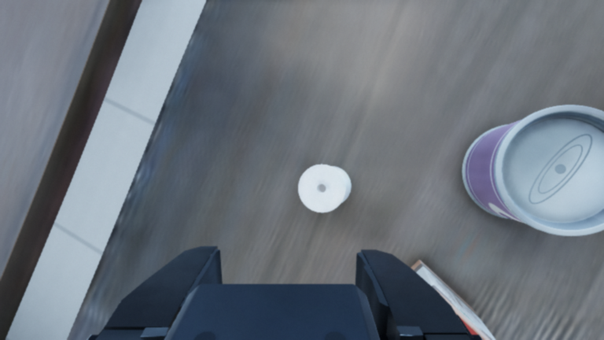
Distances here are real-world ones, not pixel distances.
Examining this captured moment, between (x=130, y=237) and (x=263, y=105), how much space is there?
164mm

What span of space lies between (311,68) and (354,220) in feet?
0.395

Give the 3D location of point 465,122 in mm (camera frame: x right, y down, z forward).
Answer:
(113, -33, 222)

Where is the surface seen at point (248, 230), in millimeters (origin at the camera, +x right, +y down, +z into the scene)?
(-43, 49, 255)

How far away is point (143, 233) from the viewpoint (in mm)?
276

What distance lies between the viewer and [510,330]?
0.214m

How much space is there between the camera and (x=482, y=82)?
220 mm

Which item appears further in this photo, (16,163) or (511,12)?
(511,12)

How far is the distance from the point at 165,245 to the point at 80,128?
0.150m

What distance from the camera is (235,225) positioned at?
257mm

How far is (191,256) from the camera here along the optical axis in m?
0.108

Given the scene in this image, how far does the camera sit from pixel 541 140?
0.163m

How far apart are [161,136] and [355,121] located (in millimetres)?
163

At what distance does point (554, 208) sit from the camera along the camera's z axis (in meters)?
0.161

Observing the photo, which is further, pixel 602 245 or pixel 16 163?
pixel 602 245

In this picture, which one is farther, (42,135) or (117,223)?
(117,223)

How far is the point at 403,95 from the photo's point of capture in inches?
9.10

